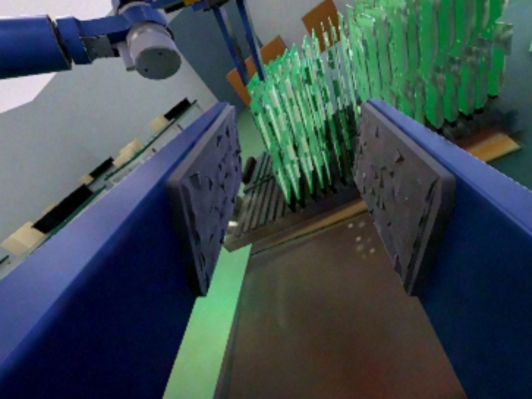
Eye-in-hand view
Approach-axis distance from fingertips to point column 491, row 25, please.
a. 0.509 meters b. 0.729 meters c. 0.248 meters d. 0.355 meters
c
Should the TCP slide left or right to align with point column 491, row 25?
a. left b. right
b
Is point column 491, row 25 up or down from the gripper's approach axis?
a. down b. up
b
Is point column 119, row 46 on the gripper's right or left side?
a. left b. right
a
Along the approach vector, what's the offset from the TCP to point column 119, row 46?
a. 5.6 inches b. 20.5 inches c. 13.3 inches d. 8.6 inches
c
